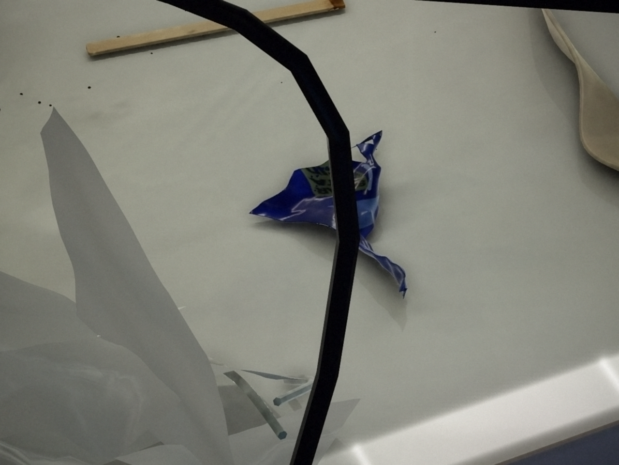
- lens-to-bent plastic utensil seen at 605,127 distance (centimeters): 70.2
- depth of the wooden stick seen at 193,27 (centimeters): 75.0
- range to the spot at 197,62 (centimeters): 74.1
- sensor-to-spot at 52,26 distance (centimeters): 75.8
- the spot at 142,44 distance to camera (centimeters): 74.6
